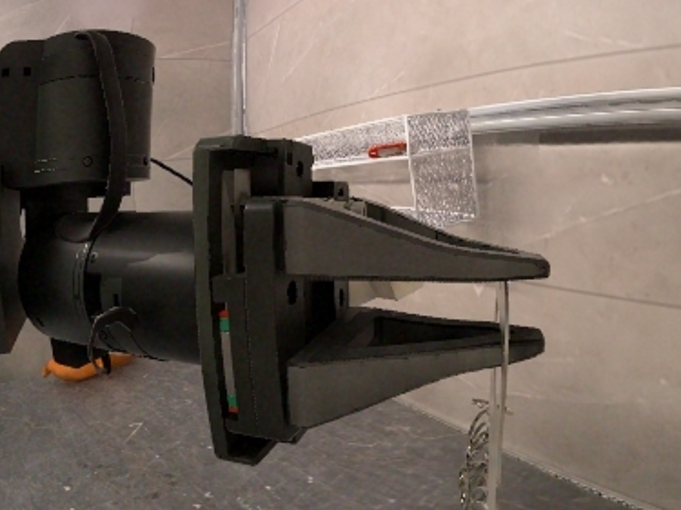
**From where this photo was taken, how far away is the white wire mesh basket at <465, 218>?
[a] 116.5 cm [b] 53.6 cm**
[b] 53.6 cm

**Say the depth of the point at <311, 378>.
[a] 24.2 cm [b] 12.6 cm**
[b] 12.6 cm

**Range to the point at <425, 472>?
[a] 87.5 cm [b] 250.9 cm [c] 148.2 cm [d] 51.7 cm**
[d] 51.7 cm

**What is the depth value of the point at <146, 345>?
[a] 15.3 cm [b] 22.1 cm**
[a] 15.3 cm

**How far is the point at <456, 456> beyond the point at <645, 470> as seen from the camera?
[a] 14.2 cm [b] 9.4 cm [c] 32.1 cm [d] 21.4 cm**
[a] 14.2 cm

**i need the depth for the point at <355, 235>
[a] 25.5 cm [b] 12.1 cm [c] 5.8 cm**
[b] 12.1 cm

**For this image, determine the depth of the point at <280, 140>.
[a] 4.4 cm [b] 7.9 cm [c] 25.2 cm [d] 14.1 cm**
[d] 14.1 cm

